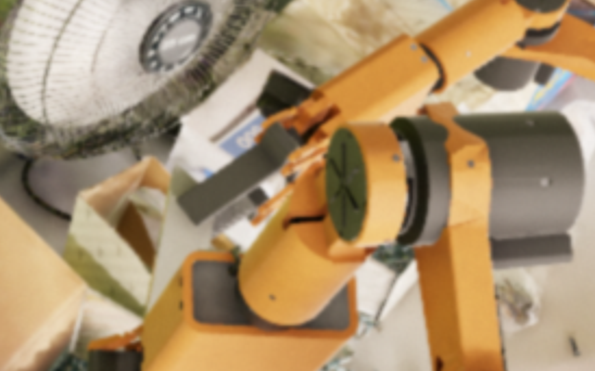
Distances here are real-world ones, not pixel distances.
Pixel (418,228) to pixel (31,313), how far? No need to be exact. Roughly 0.72 m
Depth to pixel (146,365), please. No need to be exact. Roughly 0.94 m
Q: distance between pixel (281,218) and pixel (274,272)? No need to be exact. Roughly 0.03 m
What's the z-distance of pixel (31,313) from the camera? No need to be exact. Roughly 1.44 m
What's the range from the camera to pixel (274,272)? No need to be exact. Roughly 0.83 m
